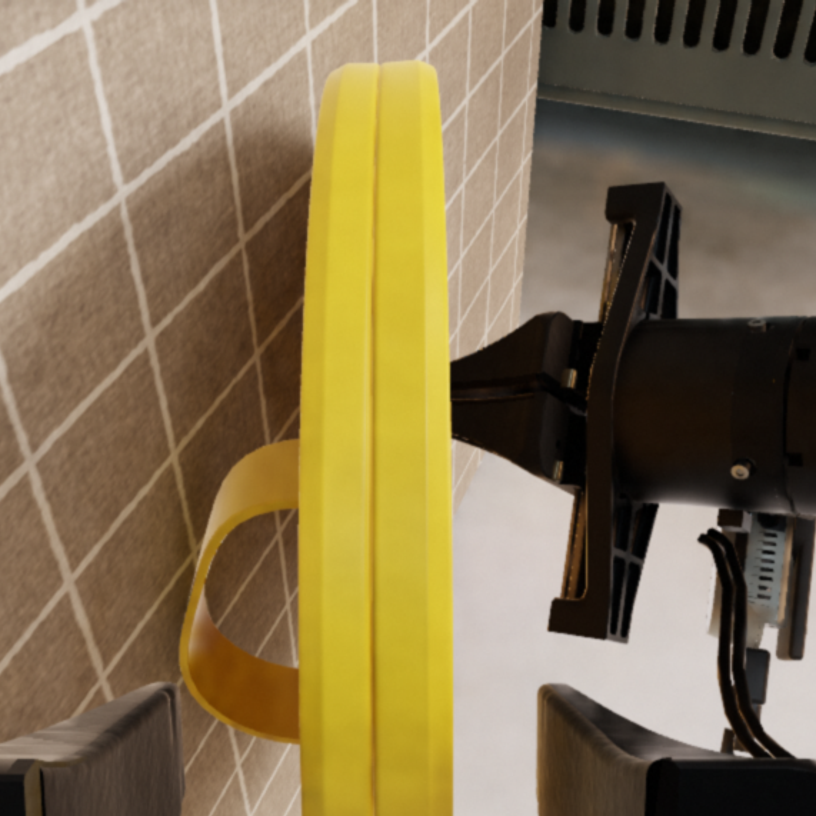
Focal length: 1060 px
- My hand camera: how far up or down to point (456, 156) from my aim?
- Up by 13 centimeters
- I need to line up with point (247, 588). How far sideways?
- Left by 4 centimeters
- From the wrist camera view, how far is point (756, 570) from the fingertips?
- 22 centimeters
- Does point (456, 156) appear on the left or right relative to the tool tip?
- Right
- How much does the wrist need to advance for the fingertips to be even with point (456, 156)?
- 31 centimeters
